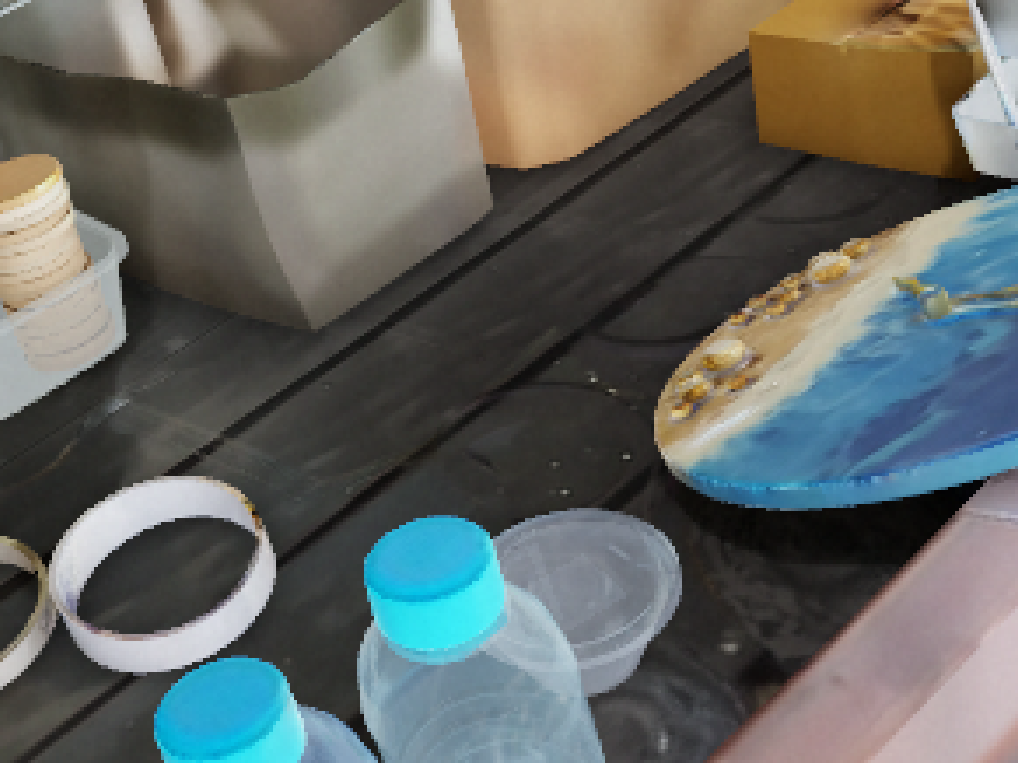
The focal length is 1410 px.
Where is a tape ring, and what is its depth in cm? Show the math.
Pixel: (113, 530)
Opposite edges: (66, 621), (261, 524)
Apparent size = √((261 - 66)² + (621 - 524)²) = 218 px
True size ≈ 7.9 cm
Distance = focal length × true size / apparent size = 1410 × 7.9 / 218 = 51.1 cm
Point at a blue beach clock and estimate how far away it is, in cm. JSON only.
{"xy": [1016, 358], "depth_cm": 41.1}
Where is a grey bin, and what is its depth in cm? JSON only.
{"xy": [313, 89], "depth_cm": 60.3}
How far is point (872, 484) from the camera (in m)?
0.393
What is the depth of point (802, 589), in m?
0.452
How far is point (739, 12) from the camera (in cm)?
77.6
